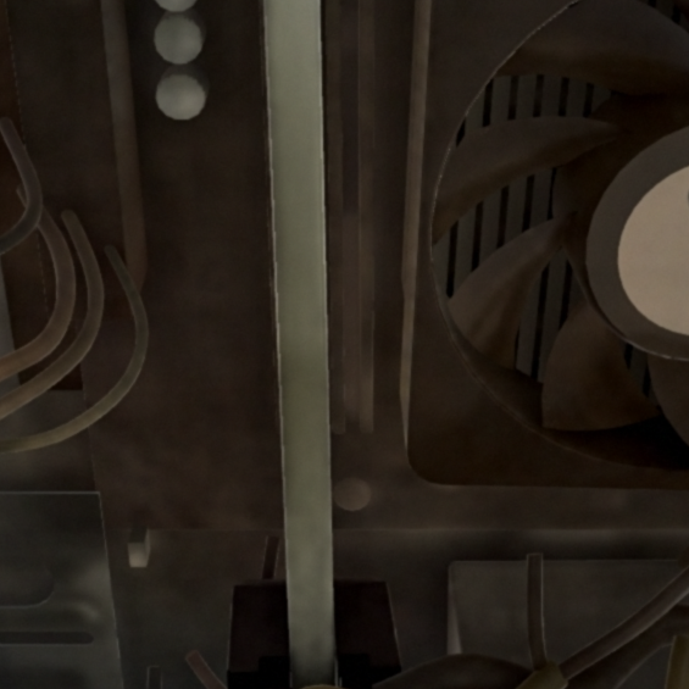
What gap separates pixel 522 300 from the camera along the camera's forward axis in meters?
0.16

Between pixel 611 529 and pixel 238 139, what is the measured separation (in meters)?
0.10

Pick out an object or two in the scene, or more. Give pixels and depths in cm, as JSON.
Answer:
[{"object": "pale green memory stick", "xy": [298, 249], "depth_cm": 13.5}]

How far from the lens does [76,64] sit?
6.53 inches

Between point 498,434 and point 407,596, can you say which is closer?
point 498,434

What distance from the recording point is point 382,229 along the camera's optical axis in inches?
7.87

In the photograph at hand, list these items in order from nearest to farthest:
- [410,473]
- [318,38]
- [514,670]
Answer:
1. [318,38]
2. [514,670]
3. [410,473]

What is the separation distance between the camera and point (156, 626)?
0.25 meters

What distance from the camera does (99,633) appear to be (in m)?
0.24

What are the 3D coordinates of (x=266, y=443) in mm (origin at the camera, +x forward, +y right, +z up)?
(221, -15, -18)

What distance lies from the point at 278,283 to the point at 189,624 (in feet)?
0.43

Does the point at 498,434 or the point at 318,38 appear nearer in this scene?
the point at 318,38

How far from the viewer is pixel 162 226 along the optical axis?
199 mm

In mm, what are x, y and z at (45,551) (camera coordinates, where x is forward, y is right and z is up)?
(232, -59, -41)

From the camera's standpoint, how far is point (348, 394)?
0.709 feet

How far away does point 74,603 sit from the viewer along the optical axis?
0.783ft

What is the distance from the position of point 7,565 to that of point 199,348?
0.07m

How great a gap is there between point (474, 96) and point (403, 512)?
112 mm
